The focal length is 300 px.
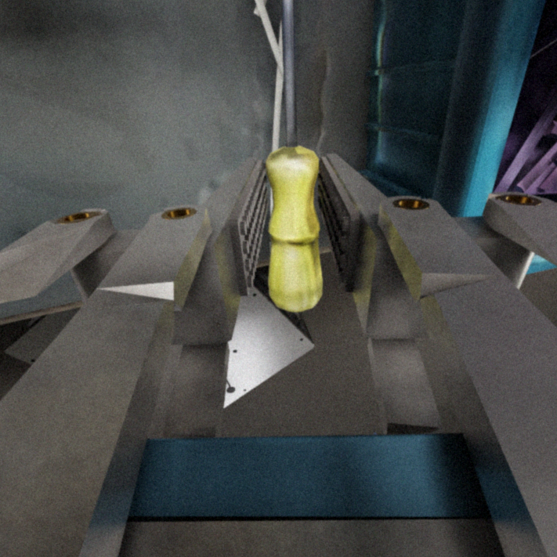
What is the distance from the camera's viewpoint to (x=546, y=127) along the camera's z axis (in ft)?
0.393

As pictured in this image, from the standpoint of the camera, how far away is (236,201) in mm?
74

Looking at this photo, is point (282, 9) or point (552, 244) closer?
point (552, 244)

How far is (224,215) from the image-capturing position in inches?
2.53

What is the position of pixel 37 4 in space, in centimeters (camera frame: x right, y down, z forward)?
(-9.8, -11.2, 12.5)

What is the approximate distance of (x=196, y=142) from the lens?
0.162 m

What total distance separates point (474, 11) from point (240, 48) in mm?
101

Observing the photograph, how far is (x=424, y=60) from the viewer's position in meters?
0.120

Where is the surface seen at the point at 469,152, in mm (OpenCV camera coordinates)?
(64, -42, 98)

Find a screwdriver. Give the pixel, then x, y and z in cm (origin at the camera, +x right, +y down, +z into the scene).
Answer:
[302,264], at (1.1, -0.6, 13.3)

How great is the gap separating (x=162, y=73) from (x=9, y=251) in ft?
0.457

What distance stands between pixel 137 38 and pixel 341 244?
0.471 feet

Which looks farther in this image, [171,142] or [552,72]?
[171,142]

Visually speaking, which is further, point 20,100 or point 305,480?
point 20,100

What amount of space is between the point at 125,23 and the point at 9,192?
10.2cm

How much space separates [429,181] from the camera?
0.131m

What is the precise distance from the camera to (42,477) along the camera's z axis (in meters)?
0.016

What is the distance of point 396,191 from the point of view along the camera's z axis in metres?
0.148
